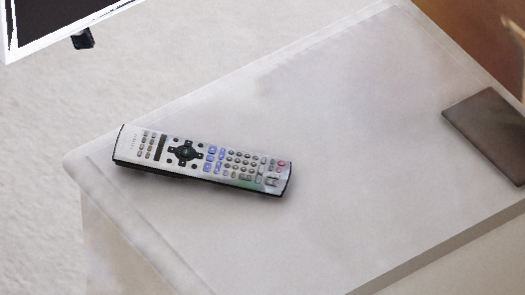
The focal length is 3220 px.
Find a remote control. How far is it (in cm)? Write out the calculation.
Position in the image: (182, 165)
Opposite edges: (115, 143), (289, 181)
Apparent size = sqrt((289 - 115)**2 + (181 - 143)**2) = 178 px
Real size ~ 19.3 cm
Depth = focal length * real size / apparent size = 3220 * 19.3 / 178 = 349.1 cm
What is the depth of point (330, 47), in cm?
363.4
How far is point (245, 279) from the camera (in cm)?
337.0
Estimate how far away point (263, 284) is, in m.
3.365
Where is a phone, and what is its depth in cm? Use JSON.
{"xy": [520, 152], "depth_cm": 350.2}
